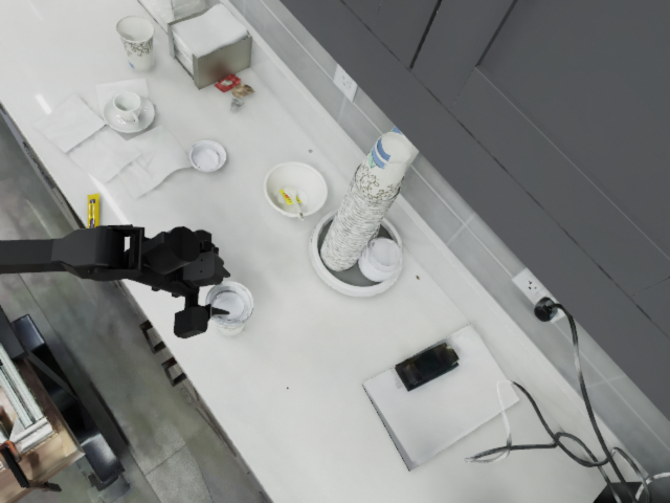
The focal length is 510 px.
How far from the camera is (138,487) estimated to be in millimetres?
1675

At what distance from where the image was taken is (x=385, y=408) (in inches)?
42.63

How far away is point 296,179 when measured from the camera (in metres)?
1.282

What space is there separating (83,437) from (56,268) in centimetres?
106.9

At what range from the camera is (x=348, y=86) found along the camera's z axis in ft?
3.746

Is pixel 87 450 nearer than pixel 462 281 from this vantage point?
No

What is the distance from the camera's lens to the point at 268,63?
133.4 cm

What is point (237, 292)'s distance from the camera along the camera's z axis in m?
1.022

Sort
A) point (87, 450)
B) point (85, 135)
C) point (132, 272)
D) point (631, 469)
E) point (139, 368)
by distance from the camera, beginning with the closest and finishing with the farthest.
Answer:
point (132, 272)
point (631, 469)
point (85, 135)
point (87, 450)
point (139, 368)

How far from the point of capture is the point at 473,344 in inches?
46.68

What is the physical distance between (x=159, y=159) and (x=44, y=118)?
11.36 inches

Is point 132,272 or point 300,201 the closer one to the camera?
point 132,272

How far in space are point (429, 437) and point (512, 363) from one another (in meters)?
0.264

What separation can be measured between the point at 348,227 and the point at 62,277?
1.382 meters

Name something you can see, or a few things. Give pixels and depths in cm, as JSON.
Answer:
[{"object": "patterned paper cup", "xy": [140, 30], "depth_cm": 130.5}, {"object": "white board", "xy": [410, 399], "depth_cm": 110.1}, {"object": "white napkin", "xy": [151, 144], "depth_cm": 125.3}, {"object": "napkins", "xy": [209, 33], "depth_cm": 130.4}]

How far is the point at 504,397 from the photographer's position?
1.144m

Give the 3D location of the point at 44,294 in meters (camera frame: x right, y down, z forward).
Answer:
(-1.070, 0.160, 1.879)

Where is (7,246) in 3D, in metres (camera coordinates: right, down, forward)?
(-0.464, -0.007, 0.723)
